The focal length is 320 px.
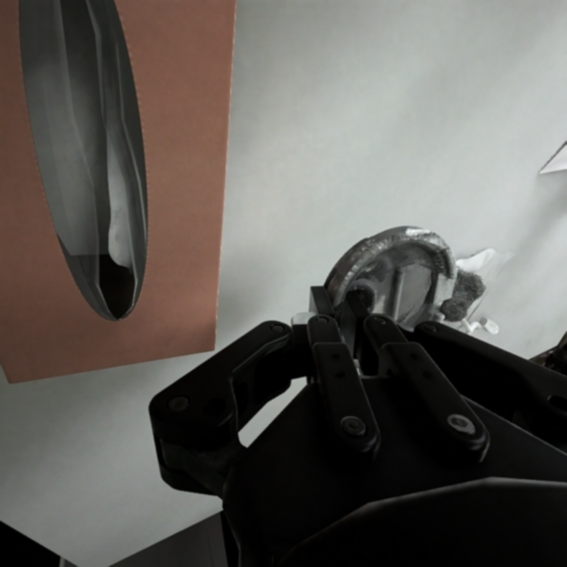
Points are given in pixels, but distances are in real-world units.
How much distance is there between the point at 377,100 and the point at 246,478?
33.0 cm

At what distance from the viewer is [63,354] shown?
7.01 inches

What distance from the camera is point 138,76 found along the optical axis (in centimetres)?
12.5

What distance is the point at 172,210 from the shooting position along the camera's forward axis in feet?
0.519

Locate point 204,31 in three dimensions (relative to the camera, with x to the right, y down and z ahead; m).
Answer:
(-0.032, -0.101, 0.127)

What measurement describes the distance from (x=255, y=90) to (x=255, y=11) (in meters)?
0.049

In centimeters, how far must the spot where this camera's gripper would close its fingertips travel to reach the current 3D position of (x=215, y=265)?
7.0

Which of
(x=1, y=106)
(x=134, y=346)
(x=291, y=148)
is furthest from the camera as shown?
(x=291, y=148)

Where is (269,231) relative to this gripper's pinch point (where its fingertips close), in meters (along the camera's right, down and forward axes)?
(-0.040, -0.065, 0.155)

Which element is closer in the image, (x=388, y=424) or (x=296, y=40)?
(x=388, y=424)

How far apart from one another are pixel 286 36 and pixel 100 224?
0.199m

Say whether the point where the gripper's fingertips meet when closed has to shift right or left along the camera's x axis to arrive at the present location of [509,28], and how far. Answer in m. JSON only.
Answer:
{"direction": "right", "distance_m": 0.198}

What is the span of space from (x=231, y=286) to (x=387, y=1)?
28.7 cm

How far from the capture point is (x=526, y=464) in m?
0.071

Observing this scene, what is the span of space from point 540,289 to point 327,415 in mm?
773

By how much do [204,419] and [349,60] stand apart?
0.999 ft

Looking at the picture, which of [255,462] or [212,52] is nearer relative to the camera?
[255,462]

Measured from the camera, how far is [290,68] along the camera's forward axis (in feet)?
0.840

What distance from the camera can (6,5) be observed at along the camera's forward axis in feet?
0.337

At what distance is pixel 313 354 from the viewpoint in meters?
0.105

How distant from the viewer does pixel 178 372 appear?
0.384m

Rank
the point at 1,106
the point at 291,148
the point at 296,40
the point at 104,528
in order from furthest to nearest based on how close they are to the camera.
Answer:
the point at 104,528
the point at 291,148
the point at 296,40
the point at 1,106

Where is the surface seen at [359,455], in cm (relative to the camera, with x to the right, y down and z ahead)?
(1.6, 3.7, 6.8)

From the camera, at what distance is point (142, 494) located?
489 millimetres

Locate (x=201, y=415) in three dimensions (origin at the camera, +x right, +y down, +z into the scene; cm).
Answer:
(-2.1, 3.4, 8.1)

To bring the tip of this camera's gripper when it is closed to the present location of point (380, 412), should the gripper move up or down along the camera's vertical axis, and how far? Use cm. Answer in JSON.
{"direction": "down", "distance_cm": 2.4}

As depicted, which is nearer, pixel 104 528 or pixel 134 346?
pixel 134 346
